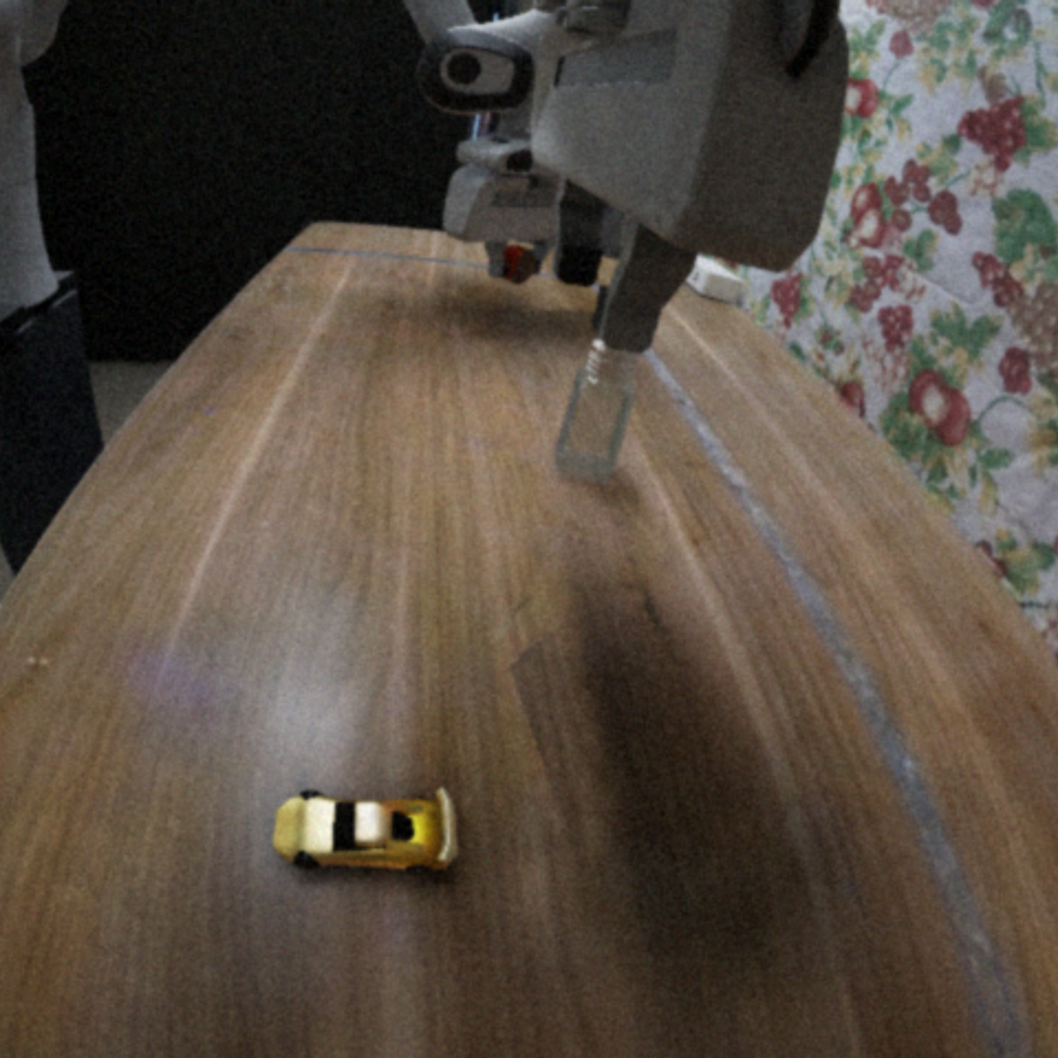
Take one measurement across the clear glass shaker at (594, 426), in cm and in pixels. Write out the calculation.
Physical size ~ 4.0 cm
Edge pixels: (564, 418), (623, 435)
Size in the image = sqrt((623 - 564)**2 + (435 - 418)**2) = 61 px
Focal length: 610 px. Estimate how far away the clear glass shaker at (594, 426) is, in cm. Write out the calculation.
Distance from the camera = focal length * physical size / size in the image = 610 * 4.0 / 61 = 40.0 cm
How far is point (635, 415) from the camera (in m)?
0.509
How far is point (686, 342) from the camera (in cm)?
70.2
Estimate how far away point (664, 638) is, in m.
0.308
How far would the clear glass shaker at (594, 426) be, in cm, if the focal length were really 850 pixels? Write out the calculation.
Distance from the camera = focal length * physical size / size in the image = 850 * 4.0 / 61 = 55.7 cm
